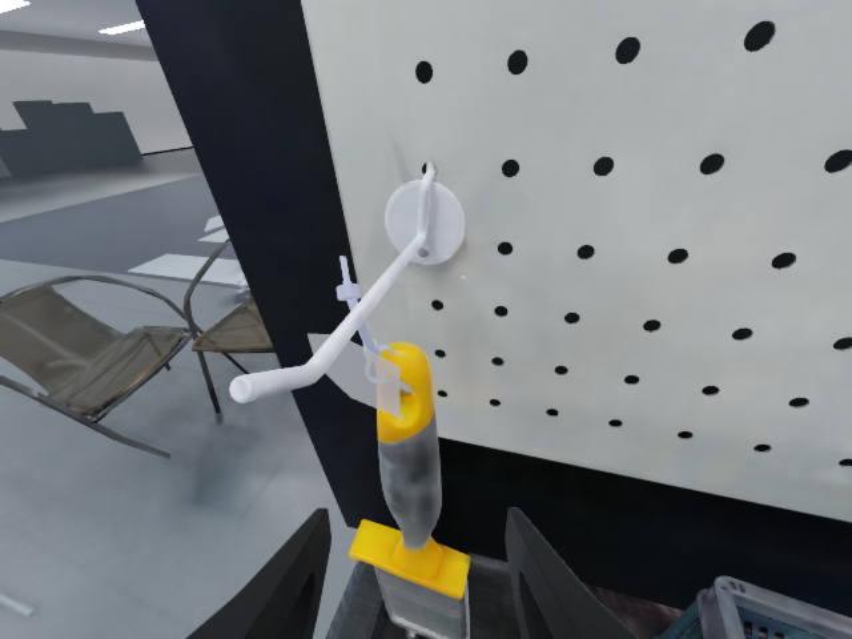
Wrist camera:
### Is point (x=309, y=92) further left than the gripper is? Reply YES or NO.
YES

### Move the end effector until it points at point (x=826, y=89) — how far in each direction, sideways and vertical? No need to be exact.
Needs 10 centimetres to the right and 12 centimetres up to point at point (x=826, y=89).

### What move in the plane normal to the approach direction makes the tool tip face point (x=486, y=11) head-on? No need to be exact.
2 centimetres to the right and 14 centimetres up to line up with point (x=486, y=11).

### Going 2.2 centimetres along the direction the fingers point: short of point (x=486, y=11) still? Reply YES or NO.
YES

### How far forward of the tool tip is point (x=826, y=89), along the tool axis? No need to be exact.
Estimated 2 centimetres.

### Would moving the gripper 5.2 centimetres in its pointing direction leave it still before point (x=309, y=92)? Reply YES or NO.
YES

